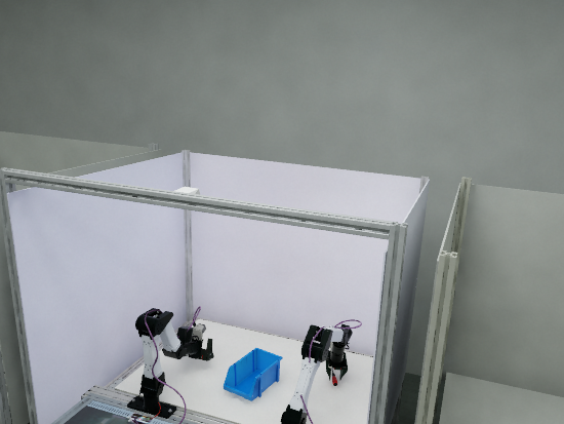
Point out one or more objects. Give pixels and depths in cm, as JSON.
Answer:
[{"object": "blue bin", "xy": [262, 367], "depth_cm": 235.8}]

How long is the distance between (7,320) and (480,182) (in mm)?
2693

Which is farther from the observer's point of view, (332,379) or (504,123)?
(504,123)

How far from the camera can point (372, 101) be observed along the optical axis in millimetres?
3354

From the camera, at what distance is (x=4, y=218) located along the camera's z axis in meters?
1.771

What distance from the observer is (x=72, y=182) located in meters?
1.622

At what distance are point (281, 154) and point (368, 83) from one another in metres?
0.788

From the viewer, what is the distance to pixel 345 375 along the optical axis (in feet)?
7.732

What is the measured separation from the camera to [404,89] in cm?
326.3

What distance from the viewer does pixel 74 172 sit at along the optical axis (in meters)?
2.180

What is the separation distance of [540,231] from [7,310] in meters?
2.154

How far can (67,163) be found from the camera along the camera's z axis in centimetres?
298.4

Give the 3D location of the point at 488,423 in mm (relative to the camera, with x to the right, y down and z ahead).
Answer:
(857, 876, 2039)

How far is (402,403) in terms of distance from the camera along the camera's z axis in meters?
3.360

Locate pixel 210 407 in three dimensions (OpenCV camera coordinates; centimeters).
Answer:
(-29.6, 81.3, 211.3)

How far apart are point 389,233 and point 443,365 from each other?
1.426 metres

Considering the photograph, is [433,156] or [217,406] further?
[433,156]

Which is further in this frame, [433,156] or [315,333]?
[433,156]
